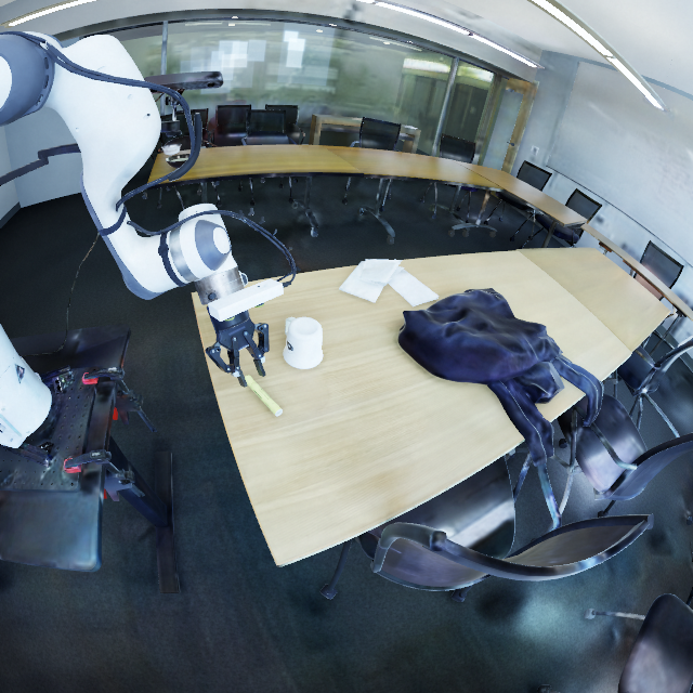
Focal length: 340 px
<question>Which is closer to the camera if you compare the point at <174, 373> and the chair at <475, 538>? Answer in JSON.</question>
<answer>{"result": "chair at <475, 538>"}</answer>
<question>Looking at this photo, what's the depth of the dark blue jacket at <446, 334>? Measure in millimeters. Answer in JSON.</question>
<answer>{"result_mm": 845}</answer>
<question>The white paper napkin at <406, 284> from the dark blue jacket at <446, 334>, distance? Measure in millimeters. Answer in JSON.</question>
<answer>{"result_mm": 313}</answer>
<question>what is distance of the white paper napkin at <406, 284> to the camera
Measure in millimeters. Answer in JSON.</question>
<answer>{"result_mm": 1101}</answer>
<question>Along the viewing direction, how far away is the white cup at <303, 332>? Measure in millimeters. Answer in JSON.</question>
<answer>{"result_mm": 740}</answer>
<question>Which is farther from the spot the photo was taken from, the point at <327, 338> or the point at <589, 357>? Answer in JSON.</question>
<answer>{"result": "point at <589, 357>"}</answer>
<question>Not the pixel distance, the real one: how far is the point at <174, 373> from the chair at <475, 538>? Measure in millimeters. Answer in JSON.</question>
<answer>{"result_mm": 1521}</answer>
<question>camera to the point at <220, 567> distance pls
Measure in millimeters. Answer in JSON.</question>
<answer>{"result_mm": 1004}</answer>
